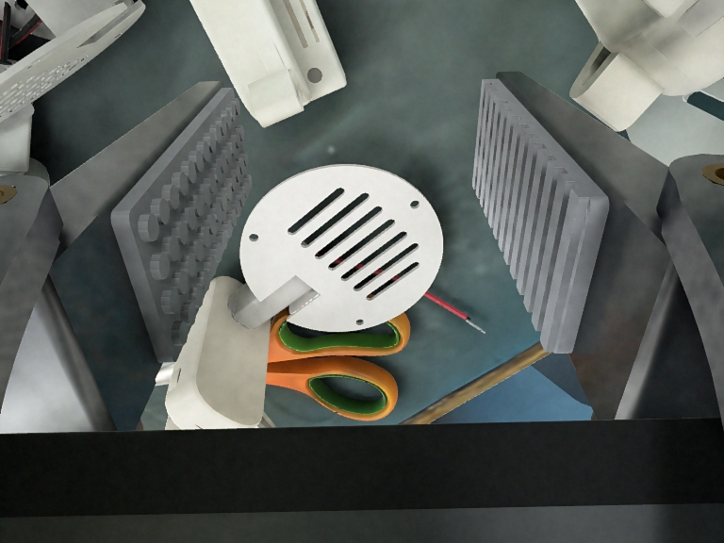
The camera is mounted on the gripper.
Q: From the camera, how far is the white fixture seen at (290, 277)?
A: Around 217 mm.
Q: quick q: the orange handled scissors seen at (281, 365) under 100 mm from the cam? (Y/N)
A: N.
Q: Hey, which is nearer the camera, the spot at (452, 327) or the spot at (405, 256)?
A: The spot at (405, 256).
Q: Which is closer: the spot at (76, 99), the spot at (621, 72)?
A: The spot at (621, 72).
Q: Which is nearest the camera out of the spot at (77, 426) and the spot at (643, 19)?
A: The spot at (77, 426).
